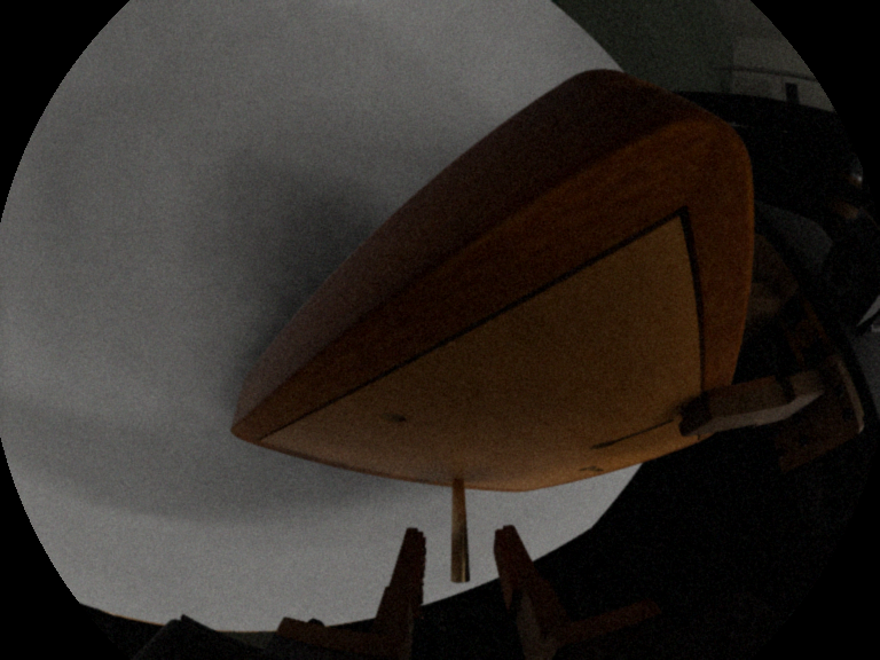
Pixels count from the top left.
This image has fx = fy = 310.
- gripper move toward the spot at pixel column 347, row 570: Left: 0.072 m, down: 0.086 m, forward: 0.062 m.
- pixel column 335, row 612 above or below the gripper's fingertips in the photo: Below.
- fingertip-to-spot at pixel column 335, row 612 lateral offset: Left: 0.106 m.
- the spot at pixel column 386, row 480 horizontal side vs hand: Left.
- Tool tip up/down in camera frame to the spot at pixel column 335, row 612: Down.
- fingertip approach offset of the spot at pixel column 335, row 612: 0.092 m.
